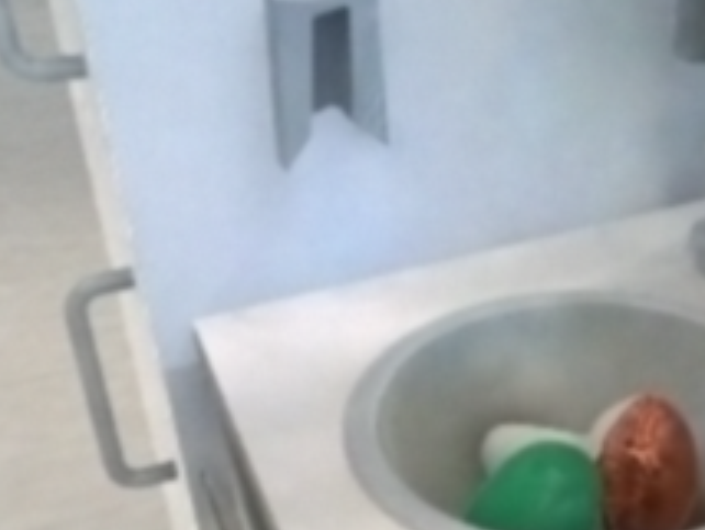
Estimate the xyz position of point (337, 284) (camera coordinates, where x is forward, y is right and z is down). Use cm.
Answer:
(44.5, -0.5, 0.8)

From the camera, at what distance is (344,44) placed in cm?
39.7

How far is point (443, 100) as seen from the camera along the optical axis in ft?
1.396

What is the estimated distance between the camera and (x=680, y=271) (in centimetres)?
42.6

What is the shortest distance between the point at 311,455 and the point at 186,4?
16.2cm

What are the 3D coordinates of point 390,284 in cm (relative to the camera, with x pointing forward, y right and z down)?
(44.2, 1.6, 0.8)

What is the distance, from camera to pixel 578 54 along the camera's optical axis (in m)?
0.436

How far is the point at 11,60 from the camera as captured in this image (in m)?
0.419

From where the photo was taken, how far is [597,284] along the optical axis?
423mm

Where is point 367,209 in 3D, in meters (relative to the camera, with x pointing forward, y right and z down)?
(0.435, 0.007, -0.023)

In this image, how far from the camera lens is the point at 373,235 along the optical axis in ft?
1.446

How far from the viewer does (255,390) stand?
0.381 meters

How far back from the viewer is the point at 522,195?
0.455 metres
